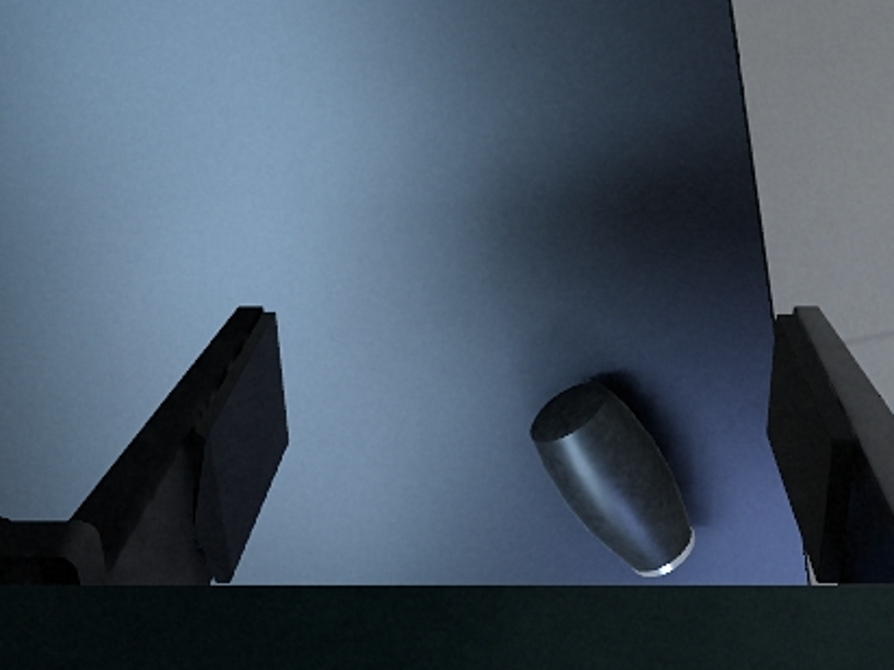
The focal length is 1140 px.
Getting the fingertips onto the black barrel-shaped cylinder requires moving 21 millimetres right, 62 millimetres down and 62 millimetres forward.
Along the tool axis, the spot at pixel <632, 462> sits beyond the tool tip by 65 millimetres.
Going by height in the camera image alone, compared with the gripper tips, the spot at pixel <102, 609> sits lower.
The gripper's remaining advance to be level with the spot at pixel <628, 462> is 64 millimetres.
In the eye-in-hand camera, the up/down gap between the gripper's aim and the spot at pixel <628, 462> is 57 millimetres down.
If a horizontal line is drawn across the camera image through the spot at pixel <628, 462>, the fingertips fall above it.
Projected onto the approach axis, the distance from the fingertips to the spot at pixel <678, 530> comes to 68 millimetres.
